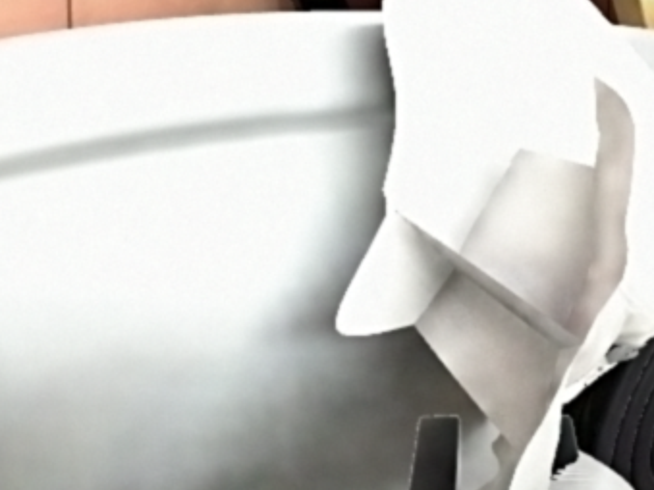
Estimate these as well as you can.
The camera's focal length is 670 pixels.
> Find the real distance, not the image one, between the spot at (624,379) and the spot at (49,39). A rough figure will do.
It's about 7 in.
> Say the depth of the spot at (170,205). A rough figure will do.
5 in.
> From the spot at (500,272), how far is the spot at (369,178)? A rough figure will do.
About 2 in, straight-line.
> which one closer to camera, the spot at (369,178) or the spot at (500,272)?
The spot at (500,272).
> Guess how far the spot at (572,193) is from the lens. A rough figure will do.
4 in, roughly.
> Would you say the spot at (130,107) is behind the spot at (624,379), depth-wise, from the camera's view? Answer yes or no.
No.
> how far the spot at (130,107) from the spot at (572,193)
A rough figure will do.
Around 3 in, point to point.
